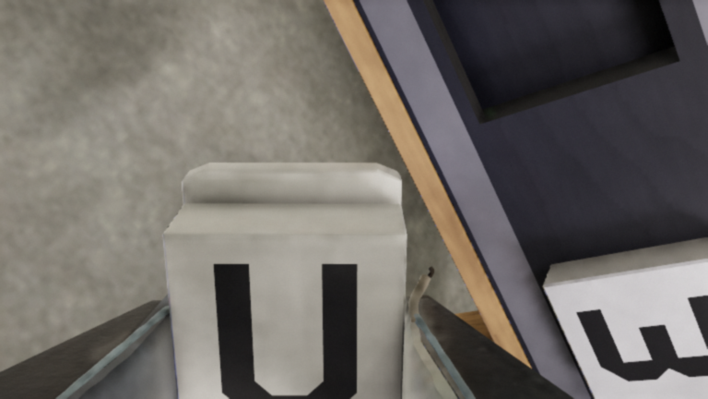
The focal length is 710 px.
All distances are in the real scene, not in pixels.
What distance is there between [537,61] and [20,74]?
77mm

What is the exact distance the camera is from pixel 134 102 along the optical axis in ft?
0.393

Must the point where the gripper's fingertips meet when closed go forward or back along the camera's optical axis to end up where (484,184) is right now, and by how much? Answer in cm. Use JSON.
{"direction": "forward", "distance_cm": 1.9}

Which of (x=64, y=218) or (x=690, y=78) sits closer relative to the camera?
(x=690, y=78)

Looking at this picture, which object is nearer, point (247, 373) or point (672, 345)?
point (247, 373)

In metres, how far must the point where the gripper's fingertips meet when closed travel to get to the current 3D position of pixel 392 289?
0.017

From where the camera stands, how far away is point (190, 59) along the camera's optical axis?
0.414 ft

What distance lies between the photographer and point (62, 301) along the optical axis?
0.367 feet

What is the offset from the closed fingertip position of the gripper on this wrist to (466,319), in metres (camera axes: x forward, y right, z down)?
(0.063, 0.029, 0.008)

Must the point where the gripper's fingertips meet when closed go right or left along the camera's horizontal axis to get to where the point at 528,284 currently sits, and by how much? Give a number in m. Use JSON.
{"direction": "right", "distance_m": 0.031}

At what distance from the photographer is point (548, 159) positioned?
3.53 inches

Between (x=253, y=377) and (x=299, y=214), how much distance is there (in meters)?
0.016

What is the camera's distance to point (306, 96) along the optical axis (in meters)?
0.140

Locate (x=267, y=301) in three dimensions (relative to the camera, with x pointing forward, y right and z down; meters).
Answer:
(0.065, -0.008, 0.009)

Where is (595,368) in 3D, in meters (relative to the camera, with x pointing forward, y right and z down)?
(0.096, 0.033, 0.023)

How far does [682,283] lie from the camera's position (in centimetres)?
8.5

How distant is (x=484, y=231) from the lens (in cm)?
9.9

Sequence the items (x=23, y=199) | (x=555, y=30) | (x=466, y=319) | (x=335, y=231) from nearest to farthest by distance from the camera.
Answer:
(x=335, y=231), (x=555, y=30), (x=23, y=199), (x=466, y=319)

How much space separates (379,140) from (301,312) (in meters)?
0.089

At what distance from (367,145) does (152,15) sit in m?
0.050

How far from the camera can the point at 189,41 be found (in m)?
0.126

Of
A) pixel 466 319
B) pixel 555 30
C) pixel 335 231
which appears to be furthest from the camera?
pixel 466 319

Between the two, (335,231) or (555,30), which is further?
(555,30)

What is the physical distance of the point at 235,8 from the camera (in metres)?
0.132

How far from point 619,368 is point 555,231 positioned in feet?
0.066

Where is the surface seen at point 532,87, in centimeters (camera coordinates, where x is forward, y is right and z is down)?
(9.2, 2.3, -1.5)
